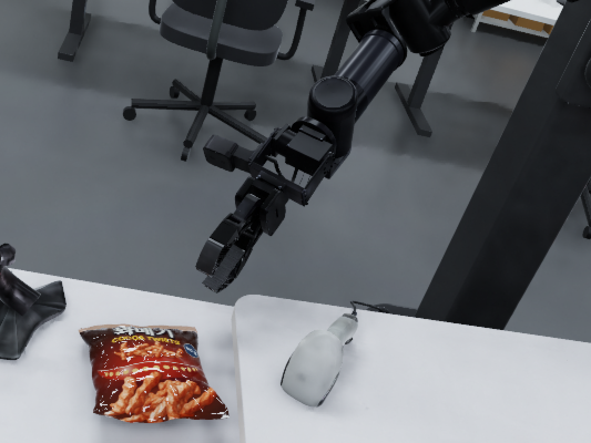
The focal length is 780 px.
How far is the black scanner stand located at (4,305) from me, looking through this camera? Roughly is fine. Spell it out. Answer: three feet
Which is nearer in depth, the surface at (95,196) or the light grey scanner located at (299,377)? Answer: the light grey scanner located at (299,377)
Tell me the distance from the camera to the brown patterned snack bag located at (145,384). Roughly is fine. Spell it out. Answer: three feet
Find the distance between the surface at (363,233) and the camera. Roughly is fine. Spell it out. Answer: ten feet
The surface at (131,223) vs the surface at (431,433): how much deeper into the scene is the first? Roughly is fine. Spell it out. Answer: five feet
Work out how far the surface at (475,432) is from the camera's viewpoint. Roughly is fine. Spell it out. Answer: four feet
